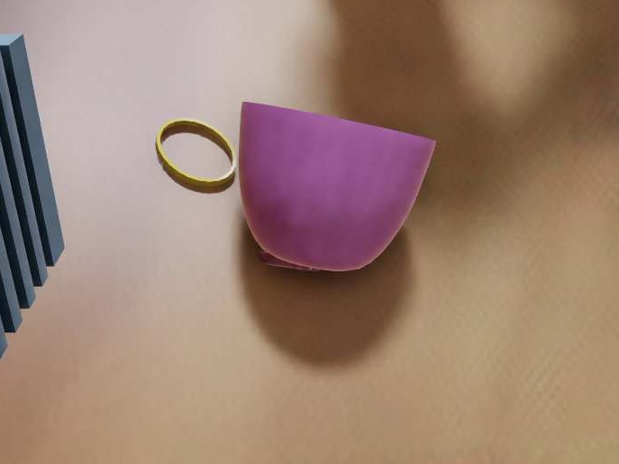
depth reading for the yellow rubber band at (191, 179): 16 centimeters.
depth at point (45, 154): 8 centimeters.
point (22, 131) depth (from camera): 8 centimeters.
measured distance the yellow rubber band at (191, 179) to point (41, 215): 8 centimeters.
point (41, 215) distance to camera: 8 centimeters.
lens-to-point (353, 122) distance: 13 centimeters.
